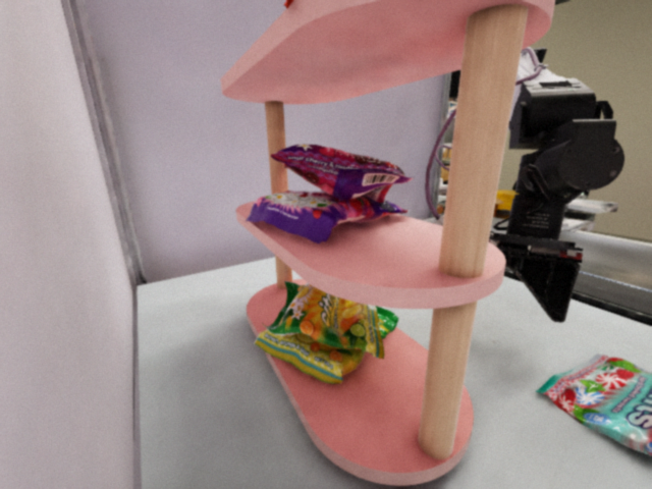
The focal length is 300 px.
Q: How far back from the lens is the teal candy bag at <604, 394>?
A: roughly 330 mm
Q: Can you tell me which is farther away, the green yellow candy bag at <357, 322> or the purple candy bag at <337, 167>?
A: the green yellow candy bag
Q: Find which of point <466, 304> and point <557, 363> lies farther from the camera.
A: point <557, 363>
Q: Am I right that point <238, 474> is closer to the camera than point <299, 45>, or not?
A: no
